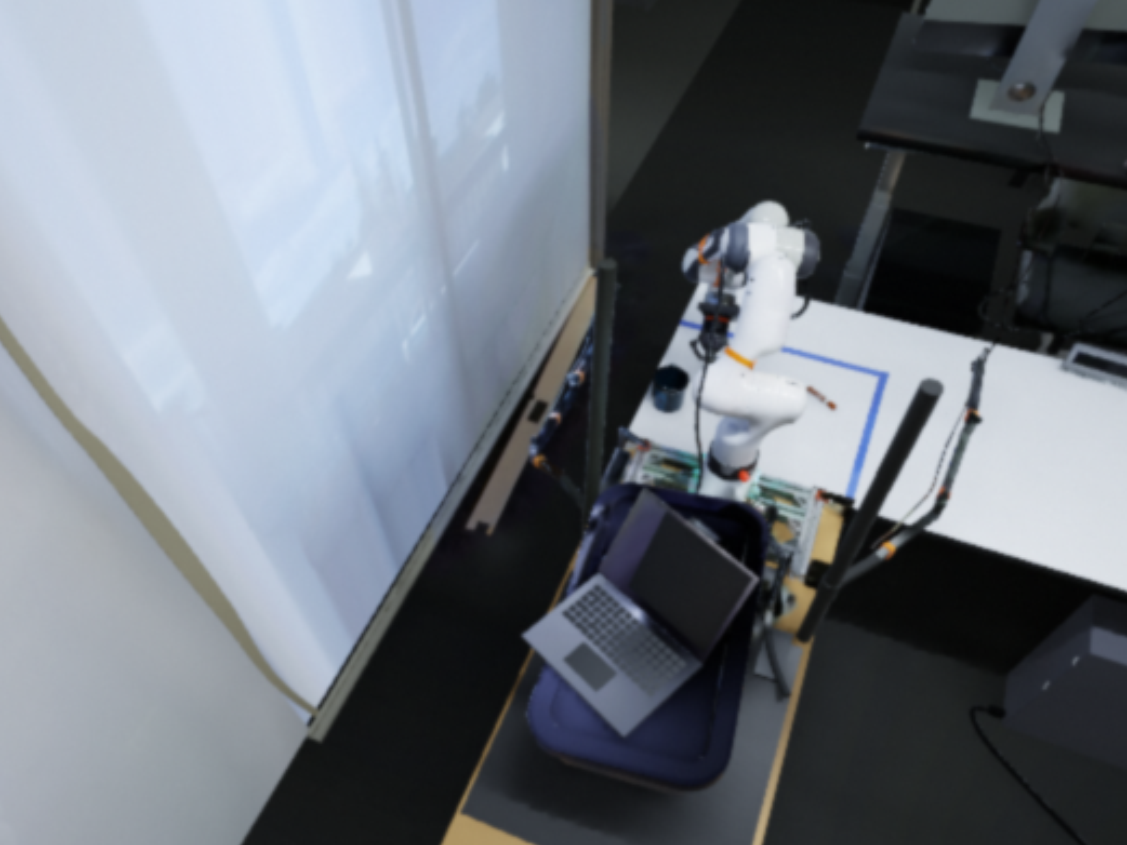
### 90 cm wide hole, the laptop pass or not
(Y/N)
Y

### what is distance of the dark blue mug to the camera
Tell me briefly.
Approximately 228 cm.

